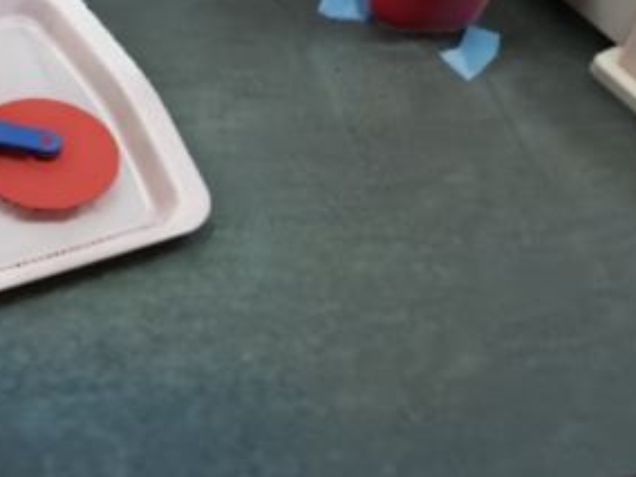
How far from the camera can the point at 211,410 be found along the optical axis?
1.637 ft

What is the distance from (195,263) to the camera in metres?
0.541

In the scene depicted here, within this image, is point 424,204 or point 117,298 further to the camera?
point 424,204

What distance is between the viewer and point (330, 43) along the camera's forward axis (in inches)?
25.46

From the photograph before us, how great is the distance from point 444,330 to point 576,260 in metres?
0.077

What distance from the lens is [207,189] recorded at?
56.8 cm

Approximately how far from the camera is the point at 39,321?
1.655ft

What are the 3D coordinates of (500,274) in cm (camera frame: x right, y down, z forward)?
(7.2, 1.4, 57.9)

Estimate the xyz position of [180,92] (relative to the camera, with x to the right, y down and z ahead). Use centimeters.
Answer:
(-5.8, -6.1, 60.0)

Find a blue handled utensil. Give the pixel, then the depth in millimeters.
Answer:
[63, 162], 544 millimeters

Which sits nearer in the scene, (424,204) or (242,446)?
(242,446)

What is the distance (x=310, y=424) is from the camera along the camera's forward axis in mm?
506

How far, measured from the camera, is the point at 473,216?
0.597 meters

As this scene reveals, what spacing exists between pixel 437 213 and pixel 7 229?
17.6 cm

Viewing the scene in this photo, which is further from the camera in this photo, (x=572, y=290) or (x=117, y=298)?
(x=572, y=290)

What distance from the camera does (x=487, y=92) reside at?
652 mm

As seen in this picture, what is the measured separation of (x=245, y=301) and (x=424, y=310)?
0.071m

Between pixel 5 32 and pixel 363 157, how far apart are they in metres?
0.159
